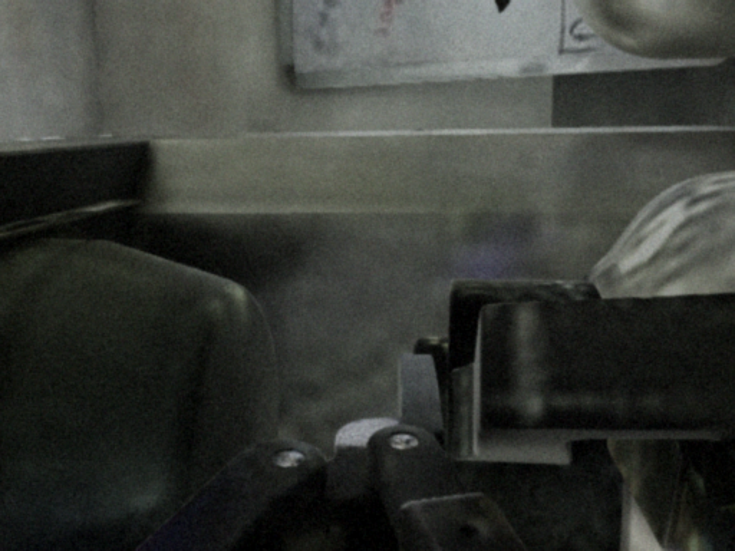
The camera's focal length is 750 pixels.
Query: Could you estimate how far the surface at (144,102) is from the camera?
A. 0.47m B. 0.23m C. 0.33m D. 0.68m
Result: D.
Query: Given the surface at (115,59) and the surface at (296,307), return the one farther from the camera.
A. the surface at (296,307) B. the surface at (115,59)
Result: B.
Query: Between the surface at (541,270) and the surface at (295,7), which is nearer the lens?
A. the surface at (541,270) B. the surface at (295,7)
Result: A.
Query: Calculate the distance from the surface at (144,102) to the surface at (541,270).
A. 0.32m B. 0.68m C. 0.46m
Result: C.
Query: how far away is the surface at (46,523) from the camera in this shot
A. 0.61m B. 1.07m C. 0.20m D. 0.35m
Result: C.
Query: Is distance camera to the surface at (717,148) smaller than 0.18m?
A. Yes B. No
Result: B.
